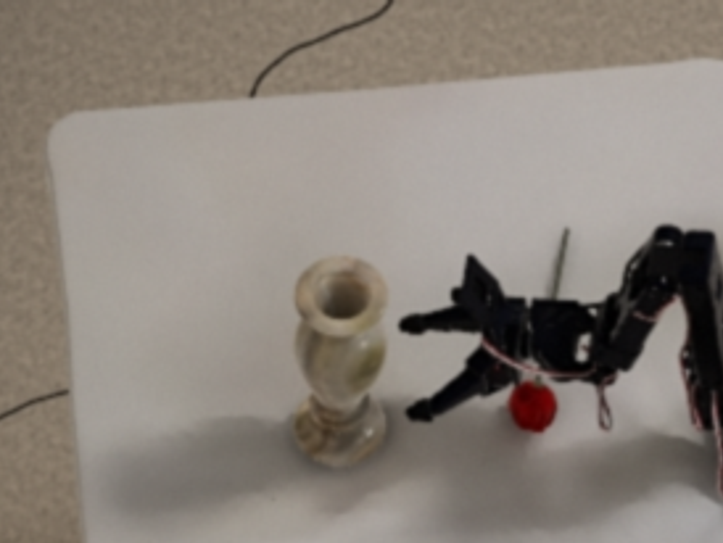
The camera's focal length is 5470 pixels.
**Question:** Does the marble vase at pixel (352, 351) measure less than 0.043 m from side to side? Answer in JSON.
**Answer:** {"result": false}

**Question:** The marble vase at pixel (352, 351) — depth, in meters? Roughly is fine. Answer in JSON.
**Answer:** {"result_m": 4.3}

